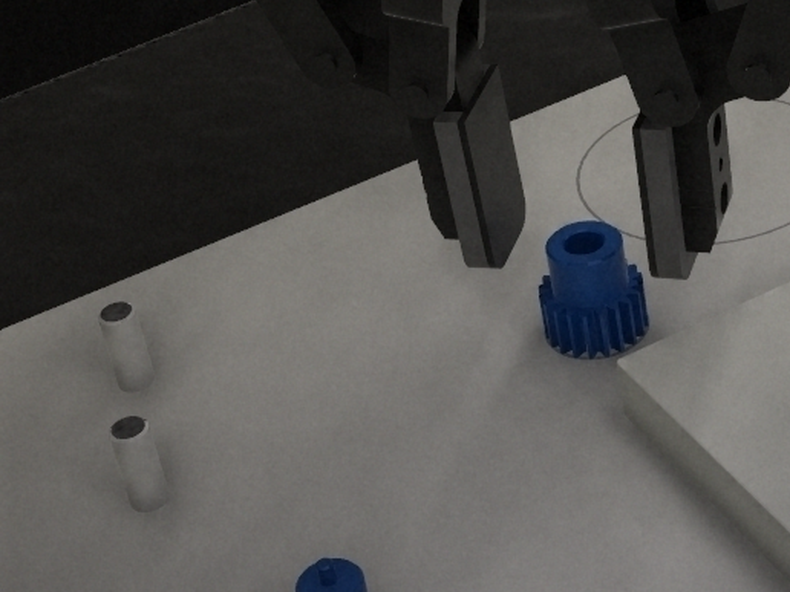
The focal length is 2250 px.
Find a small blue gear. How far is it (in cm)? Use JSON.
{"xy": [605, 315], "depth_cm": 46.3}
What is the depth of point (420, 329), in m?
0.48
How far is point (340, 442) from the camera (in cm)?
45.5
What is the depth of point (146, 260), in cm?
53.3
